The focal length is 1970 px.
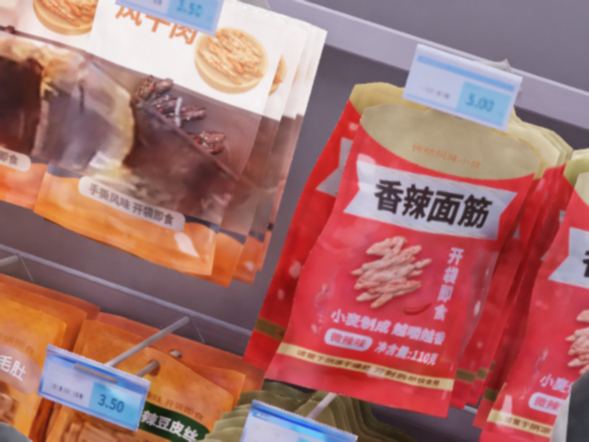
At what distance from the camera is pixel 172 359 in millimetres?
1743

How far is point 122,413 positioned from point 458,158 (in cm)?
32.7

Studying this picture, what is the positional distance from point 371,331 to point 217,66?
0.839 ft

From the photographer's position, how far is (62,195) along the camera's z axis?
65.23 inches

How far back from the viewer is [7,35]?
1.654m

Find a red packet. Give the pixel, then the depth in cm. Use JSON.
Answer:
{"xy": [395, 249], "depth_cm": 152.2}

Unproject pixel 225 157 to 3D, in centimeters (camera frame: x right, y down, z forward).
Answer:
(-5.6, -5.2, 161.0)

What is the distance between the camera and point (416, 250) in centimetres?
152.7

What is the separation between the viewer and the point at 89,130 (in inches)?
64.63

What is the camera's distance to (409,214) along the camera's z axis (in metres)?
1.518

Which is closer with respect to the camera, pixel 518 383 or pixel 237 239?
pixel 518 383

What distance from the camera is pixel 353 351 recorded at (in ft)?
5.042

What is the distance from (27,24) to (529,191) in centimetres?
44.2

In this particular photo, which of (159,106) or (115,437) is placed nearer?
(159,106)

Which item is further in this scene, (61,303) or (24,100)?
(61,303)

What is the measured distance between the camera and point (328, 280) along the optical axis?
1519 mm

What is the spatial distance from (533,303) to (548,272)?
2.7 centimetres

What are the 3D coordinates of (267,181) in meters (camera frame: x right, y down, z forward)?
(-0.023, -0.033, 1.683)
